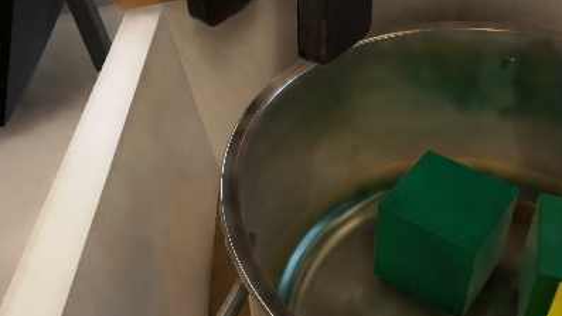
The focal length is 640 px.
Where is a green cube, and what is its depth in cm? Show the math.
Location: (455, 201)
Edges: (406, 291), (473, 168)
Size in pixels = √((473 − 406)² + (291 − 168)²) = 140 px
Physical size ≈ 4.0 cm
Distance from the camera = focal length × physical size / size in pixels = 640 × 4.0 / 140 = 18.3 cm
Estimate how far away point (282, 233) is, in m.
0.191
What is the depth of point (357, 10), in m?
0.147
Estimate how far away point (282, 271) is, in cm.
18.9
